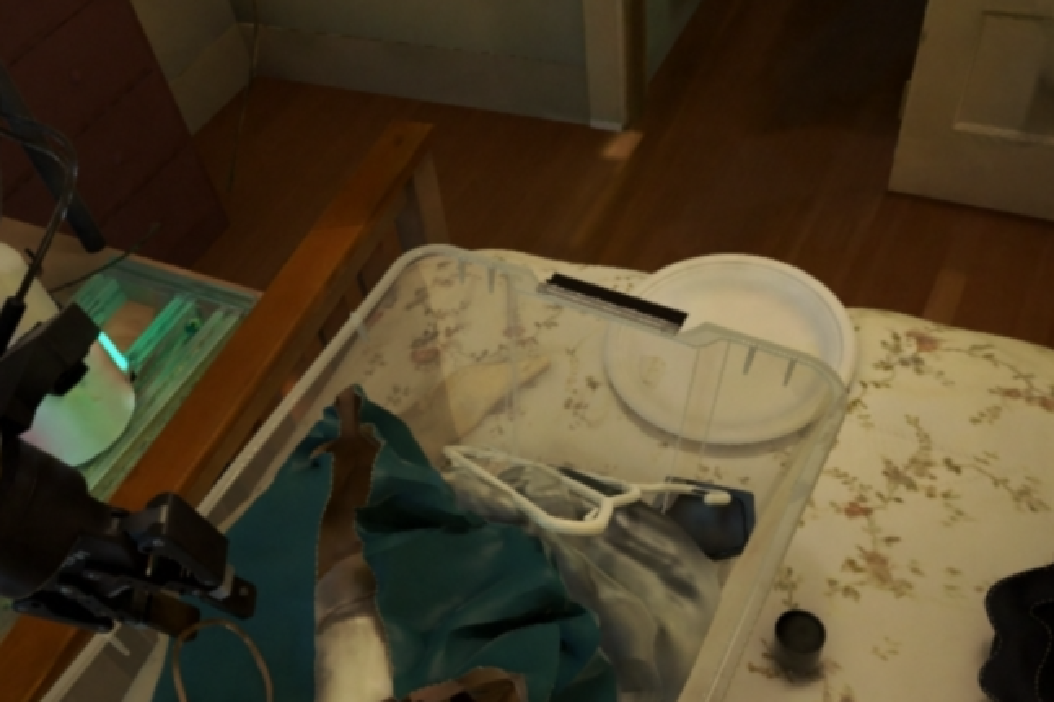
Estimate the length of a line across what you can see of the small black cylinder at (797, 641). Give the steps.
True size ≈ 5.6 cm
Opposite edges: (790, 672), (805, 610)
Apparent size = sqrt((805 - 790)^2 + (672 - 610)^2) = 64 px
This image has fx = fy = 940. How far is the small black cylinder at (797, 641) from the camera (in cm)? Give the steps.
Depth = focal length * true size / apparent size = 940 * 5.6 / 64 = 82.2 cm
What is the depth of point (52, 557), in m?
0.47
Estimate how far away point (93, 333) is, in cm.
50.1
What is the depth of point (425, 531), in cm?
64.8
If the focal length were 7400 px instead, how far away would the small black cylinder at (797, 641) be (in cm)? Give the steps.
Depth = focal length * true size / apparent size = 7400 * 5.6 / 64 = 647.5 cm
